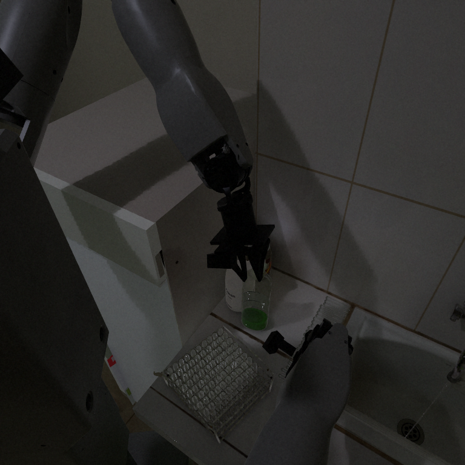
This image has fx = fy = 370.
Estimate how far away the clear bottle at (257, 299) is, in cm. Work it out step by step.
Real size ≈ 7.3 cm
Edge pixels: (241, 298), (269, 301)
Size in the image = √((269 - 241)² + (301 - 298)²) = 28 px
Distance from the camera = focal length · real size / size in the image = 370 · 7.3 / 28 = 96.5 cm
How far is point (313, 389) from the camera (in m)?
0.563
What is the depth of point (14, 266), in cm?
39.5
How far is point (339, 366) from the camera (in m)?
0.604
